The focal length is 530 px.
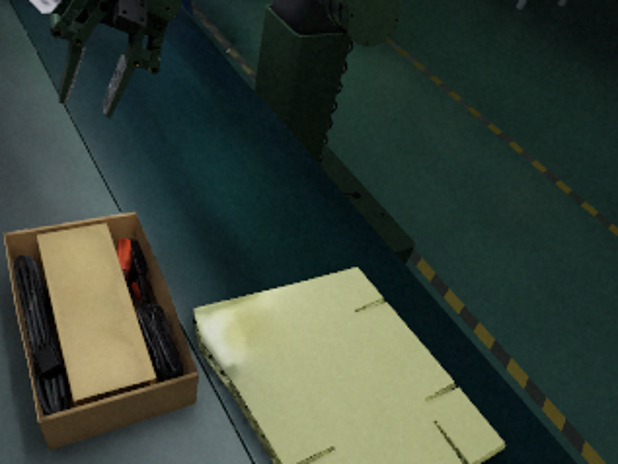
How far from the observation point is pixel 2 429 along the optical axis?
0.532m

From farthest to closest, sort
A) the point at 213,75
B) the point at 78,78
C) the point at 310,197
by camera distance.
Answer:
the point at 213,75 → the point at 78,78 → the point at 310,197

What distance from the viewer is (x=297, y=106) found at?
1.212 m

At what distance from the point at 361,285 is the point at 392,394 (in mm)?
171

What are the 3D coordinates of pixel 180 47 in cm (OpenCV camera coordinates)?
(-27.2, -38.3, 116.6)

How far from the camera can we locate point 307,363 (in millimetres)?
634

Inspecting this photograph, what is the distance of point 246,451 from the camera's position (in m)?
0.568

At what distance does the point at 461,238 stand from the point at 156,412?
1.752 m

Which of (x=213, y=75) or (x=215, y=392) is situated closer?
(x=215, y=392)

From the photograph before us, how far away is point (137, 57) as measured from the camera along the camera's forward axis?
1.897 feet

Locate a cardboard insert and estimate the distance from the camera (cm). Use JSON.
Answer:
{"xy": [96, 351], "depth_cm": 55.1}

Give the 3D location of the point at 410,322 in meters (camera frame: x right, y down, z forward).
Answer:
(0.143, 0.130, 0.744)

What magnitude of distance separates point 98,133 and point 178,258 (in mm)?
308

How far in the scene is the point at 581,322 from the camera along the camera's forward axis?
1929 millimetres

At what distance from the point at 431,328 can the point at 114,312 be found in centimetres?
42.4

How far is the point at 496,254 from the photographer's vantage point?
6.914 ft

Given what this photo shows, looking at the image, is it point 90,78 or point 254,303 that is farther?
point 90,78

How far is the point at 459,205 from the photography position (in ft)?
7.507
